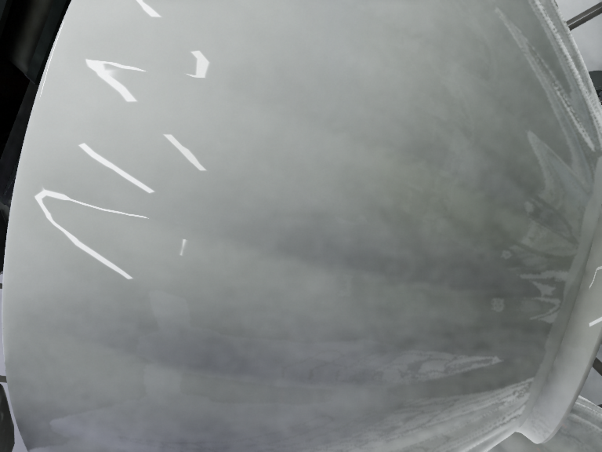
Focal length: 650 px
Could you check if the spot at (20, 369) is closer to the camera than 0.2 m?
1) No
2) Yes
2) Yes

Find the depth of the spot at (269, 419).
1) 0.07 m
2) 0.04 m
3) 0.02 m
1) 0.07 m

Estimate the distance from the camera to the spot at (397, 256).
1) 0.07 m
2) 0.03 m
3) 0.01 m
4) 0.14 m
1) 0.07 m

